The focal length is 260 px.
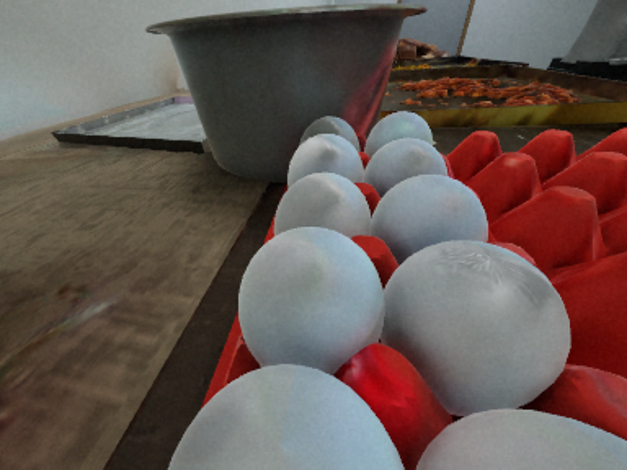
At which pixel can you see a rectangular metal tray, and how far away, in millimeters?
(172, 126), 451 millimeters

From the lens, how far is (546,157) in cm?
19.5

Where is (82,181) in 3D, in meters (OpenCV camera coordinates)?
(-0.261, -0.060, 0.266)

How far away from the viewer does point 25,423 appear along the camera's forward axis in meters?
0.085

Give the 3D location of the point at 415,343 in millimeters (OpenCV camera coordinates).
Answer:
(25, 27, 67)

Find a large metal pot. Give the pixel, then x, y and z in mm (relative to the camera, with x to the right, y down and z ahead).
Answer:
(247, 66), at (-48, -120, 178)

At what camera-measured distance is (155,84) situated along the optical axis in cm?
94.5

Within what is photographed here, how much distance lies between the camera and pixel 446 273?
0.217ft

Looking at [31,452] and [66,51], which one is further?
[66,51]

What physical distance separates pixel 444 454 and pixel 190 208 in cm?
21.2

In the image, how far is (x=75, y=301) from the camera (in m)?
0.129

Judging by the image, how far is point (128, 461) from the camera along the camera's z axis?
0.081 m

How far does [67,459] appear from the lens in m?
0.078

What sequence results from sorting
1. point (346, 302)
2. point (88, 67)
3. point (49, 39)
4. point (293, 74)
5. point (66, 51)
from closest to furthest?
point (346, 302), point (293, 74), point (49, 39), point (66, 51), point (88, 67)

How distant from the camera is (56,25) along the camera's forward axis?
60.7 cm

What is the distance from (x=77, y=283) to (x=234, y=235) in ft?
0.312

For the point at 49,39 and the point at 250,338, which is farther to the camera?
the point at 49,39

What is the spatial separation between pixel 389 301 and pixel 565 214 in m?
0.103

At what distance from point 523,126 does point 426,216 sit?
39.0 centimetres

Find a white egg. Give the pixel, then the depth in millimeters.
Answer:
(325, 315), 59 millimeters
